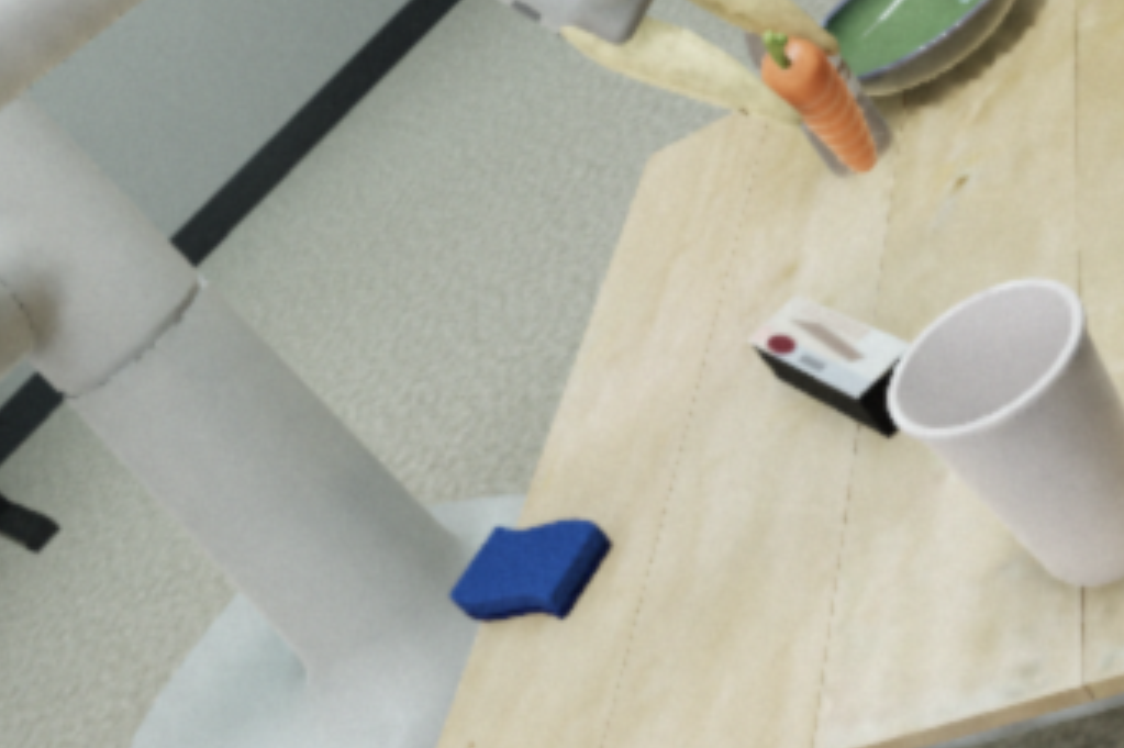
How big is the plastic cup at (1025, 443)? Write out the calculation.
Actual span ≈ 15.1 cm
Edge pixels: (961, 303), (1091, 586)
Span in the image = √((1091 − 961)² + (586 − 303)²) = 311 px
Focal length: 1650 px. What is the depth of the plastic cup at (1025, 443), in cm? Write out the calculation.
Depth = focal length × actual span / span in the image = 1650 × 15.1 / 311 = 80.1 cm
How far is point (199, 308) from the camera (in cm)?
138.8
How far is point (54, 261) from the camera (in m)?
1.315
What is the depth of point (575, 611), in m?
1.080
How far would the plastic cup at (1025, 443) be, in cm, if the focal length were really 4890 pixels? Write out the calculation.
Depth = focal length × actual span / span in the image = 4890 × 15.1 / 311 = 237.4 cm
